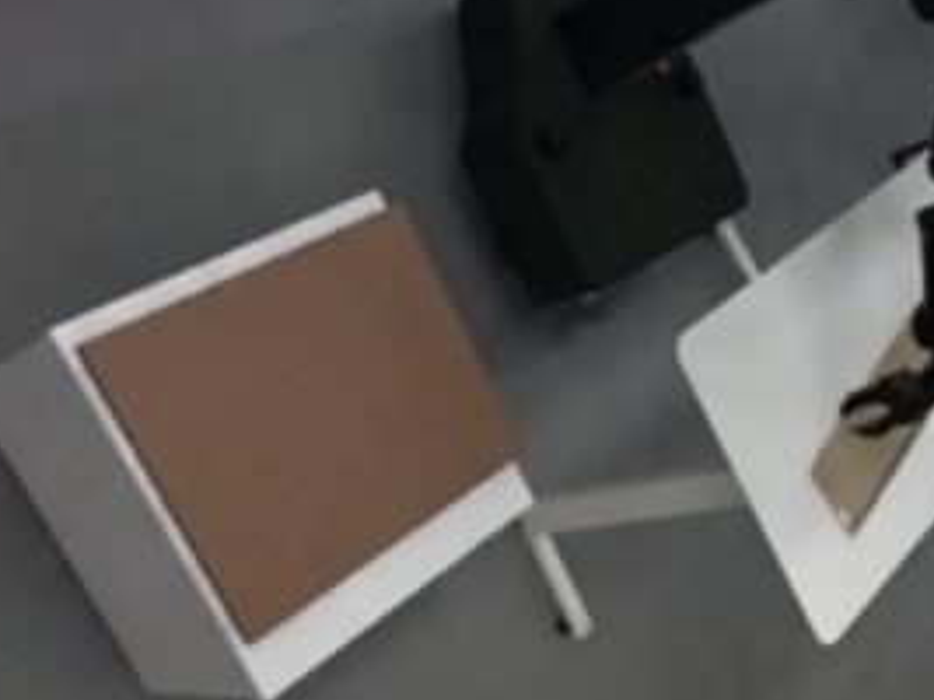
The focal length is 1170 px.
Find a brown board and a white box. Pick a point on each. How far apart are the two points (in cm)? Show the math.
Brown board: at (274, 505), depth ≈ 171.0 cm
White box: at (138, 600), depth ≈ 182.2 cm
Gap across the image ≈ 28.9 cm
Depth gap = 182.2 − 171.0 = 11.2 cm
Distance = √(gap across the image² + depth gap²) = √(28.9² + 11.2²) = 31.0 cm
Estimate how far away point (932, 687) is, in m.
3.54
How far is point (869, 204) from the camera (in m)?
2.30
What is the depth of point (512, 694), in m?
2.51
